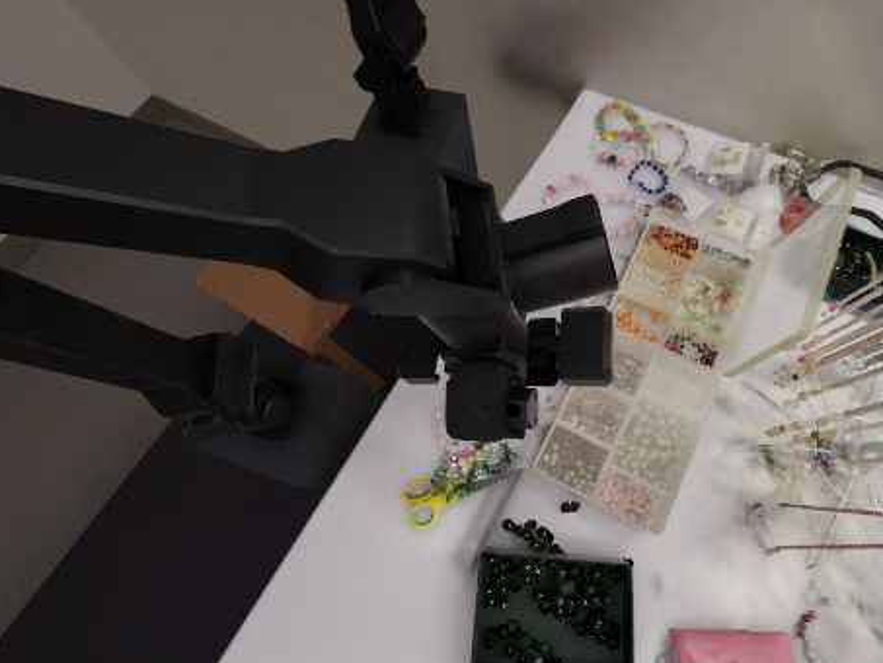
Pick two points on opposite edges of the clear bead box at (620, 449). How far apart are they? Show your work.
Actual span ≈ 17.4 cm
Opposite edges: (594, 504), (667, 353)
Span in the image = √((667 - 594)² + (504 - 353)²) = 168 px
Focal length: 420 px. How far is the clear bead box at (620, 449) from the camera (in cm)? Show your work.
Depth = focal length × actual span / span in the image = 420 × 17.4 / 168 = 43.5 cm
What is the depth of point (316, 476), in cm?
51.3
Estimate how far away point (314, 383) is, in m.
0.517
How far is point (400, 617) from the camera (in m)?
0.425
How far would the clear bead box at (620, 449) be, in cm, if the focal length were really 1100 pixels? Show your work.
Depth = focal length × actual span / span in the image = 1100 × 17.4 / 168 = 113.9 cm
